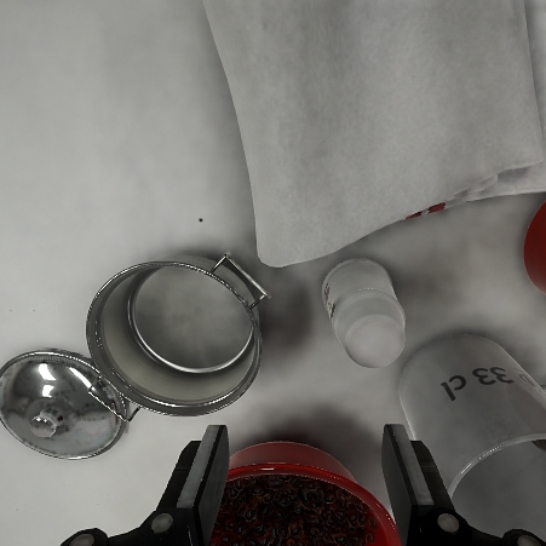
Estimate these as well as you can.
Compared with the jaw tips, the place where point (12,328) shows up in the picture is higher.
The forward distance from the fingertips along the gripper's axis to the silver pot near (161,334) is 10.7 cm.
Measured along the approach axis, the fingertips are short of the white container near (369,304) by 4.7 cm.
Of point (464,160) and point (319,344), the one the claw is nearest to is point (319,344).
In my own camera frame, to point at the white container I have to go up.
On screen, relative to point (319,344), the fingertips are lower.
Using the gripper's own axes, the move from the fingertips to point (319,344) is 0.9 cm right, 1.8 cm down and 11.0 cm forward.
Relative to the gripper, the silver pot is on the left.
